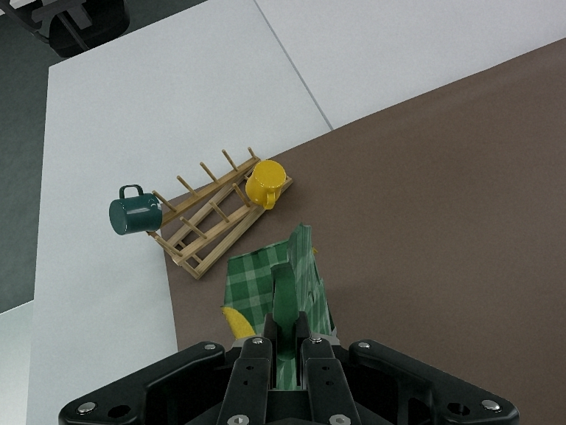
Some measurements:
What's the actual width across the yellow cup at pixel (x=261, y=187), in centimetres? -> The yellow cup at pixel (x=261, y=187): about 6.9cm.
In the real world, how wide is the dark green cup at pixel (x=149, y=212), in centimetres? -> Just about 9.3cm.
What depth would a depth sensor at the camera report for the dark green cup at pixel (x=149, y=212), in centimetres? -> 67.2cm or so.
how far away is the wooden peg rack at pixel (x=189, y=251) from the dark green cup at pixel (x=149, y=212)
In centimetres, please. -> Roughly 10.3cm in a straight line.
Where along the depth axis is the yellow cup at pixel (x=261, y=187), counting from the camera, in centimetres? -> I'd say 71.0cm.
